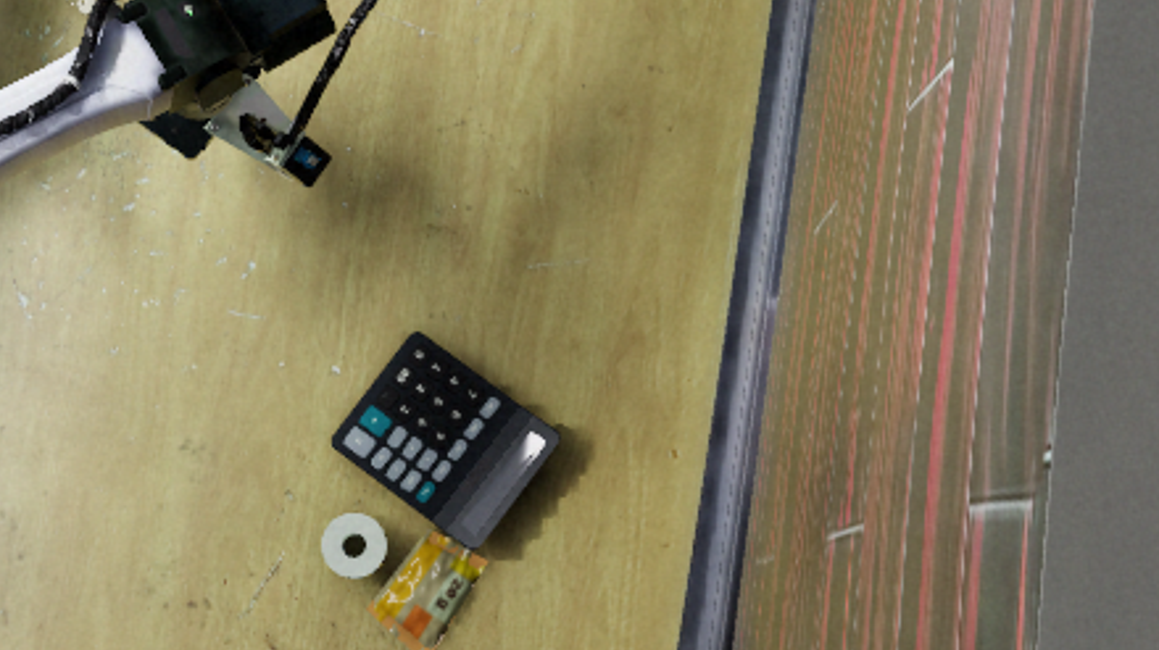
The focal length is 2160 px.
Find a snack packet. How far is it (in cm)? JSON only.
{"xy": [441, 569], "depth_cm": 173.9}
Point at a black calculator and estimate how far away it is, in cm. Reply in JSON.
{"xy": [417, 432], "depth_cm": 175.5}
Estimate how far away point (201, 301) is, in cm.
179.4
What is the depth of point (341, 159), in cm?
180.5
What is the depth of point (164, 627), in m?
1.760
